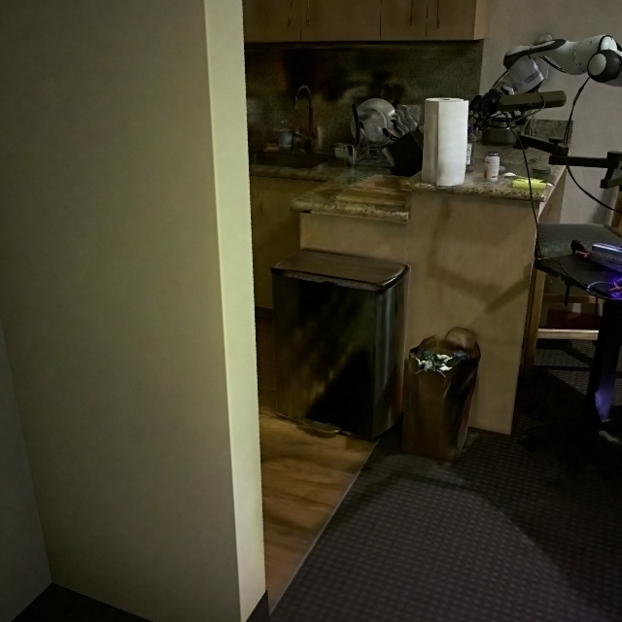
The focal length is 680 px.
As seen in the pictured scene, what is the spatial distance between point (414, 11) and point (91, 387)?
7.652ft

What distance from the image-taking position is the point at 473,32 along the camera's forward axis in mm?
2996

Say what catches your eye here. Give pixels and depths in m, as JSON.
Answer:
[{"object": "white paper towel roll", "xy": [440, 161], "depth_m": 2.377}, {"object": "paper bag", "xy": [432, 410], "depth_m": 2.431}, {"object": "trash can", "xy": [332, 352], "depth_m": 2.556}]

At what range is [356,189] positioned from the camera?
9.168ft

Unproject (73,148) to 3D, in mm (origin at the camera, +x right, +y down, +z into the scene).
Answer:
(-482, -330, 1375)

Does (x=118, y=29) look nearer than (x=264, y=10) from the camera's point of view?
Yes

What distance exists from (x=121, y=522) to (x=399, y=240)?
1.419 meters

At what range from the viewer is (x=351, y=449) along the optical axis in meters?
2.587

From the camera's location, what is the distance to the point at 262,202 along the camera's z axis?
342.5 centimetres

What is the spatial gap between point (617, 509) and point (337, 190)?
1597 millimetres

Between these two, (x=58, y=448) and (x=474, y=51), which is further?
(x=474, y=51)

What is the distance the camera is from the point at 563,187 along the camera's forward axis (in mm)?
3357

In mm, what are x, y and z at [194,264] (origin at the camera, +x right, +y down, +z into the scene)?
(-232, -92, 1355)

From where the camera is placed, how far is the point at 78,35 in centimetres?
127.6

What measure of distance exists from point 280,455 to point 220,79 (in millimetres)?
1637

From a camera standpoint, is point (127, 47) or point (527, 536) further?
point (527, 536)

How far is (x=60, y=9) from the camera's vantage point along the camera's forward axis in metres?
1.271

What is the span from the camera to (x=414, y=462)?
2509mm
